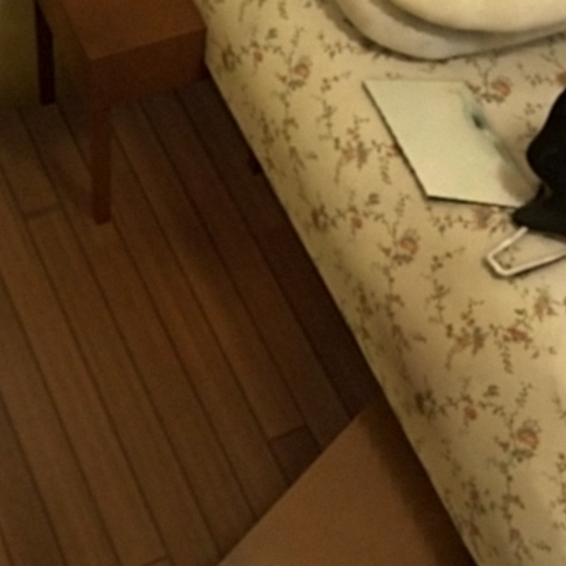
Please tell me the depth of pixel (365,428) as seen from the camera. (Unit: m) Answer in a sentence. That's 2.23 meters.
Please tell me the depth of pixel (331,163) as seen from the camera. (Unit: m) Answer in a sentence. That's 2.12 meters.
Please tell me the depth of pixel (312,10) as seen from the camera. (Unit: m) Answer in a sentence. That's 2.20 meters.
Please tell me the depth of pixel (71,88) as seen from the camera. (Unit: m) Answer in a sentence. That's 2.94 meters.
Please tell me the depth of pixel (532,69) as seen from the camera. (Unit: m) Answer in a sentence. That's 2.18 meters.
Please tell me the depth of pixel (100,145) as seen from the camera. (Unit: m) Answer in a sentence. That's 2.56 meters.
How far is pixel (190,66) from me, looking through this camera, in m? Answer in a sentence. I'd estimate 2.45 meters.
